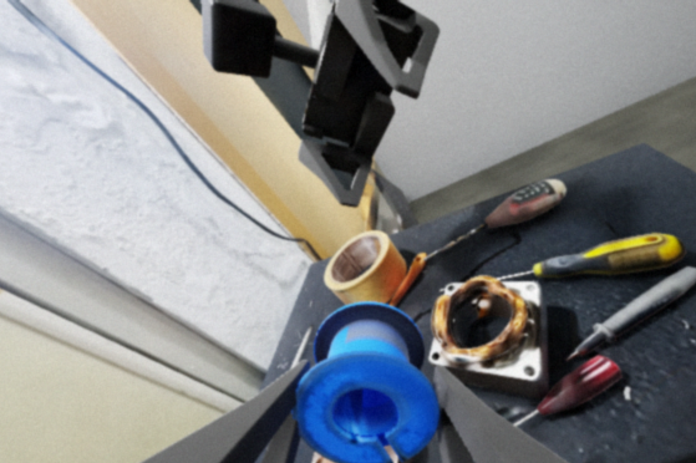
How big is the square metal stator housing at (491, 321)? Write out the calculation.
Real size ≈ 8.6 cm
Edge pixels: (487, 388), (494, 277)
Apparent size = √((494 - 487)² + (388 - 277)²) = 111 px
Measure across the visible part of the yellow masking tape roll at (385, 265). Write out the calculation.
Real size ≈ 9.8 cm
Edge pixels: (339, 299), (393, 245)
Apparent size = √((393 - 339)² + (299 - 245)²) = 76 px
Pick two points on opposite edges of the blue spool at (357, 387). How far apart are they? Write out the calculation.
Real size ≈ 4.3 cm
Edge pixels: (296, 403), (421, 372)
Apparent size = √((421 - 296)² + (403 - 372)²) = 129 px
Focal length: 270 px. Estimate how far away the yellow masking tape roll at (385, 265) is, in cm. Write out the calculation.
Depth = focal length · real size / apparent size = 270 · 9.8 / 76 = 34.8 cm
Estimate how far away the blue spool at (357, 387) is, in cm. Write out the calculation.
Depth = focal length · real size / apparent size = 270 · 4.3 / 129 = 9.0 cm
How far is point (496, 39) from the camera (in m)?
1.31
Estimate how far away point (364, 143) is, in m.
0.25
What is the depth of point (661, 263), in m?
0.20
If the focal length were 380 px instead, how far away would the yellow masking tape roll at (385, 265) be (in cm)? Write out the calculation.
Depth = focal length · real size / apparent size = 380 · 9.8 / 76 = 49.0 cm
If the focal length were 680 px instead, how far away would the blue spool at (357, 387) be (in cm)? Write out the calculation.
Depth = focal length · real size / apparent size = 680 · 4.3 / 129 = 22.7 cm
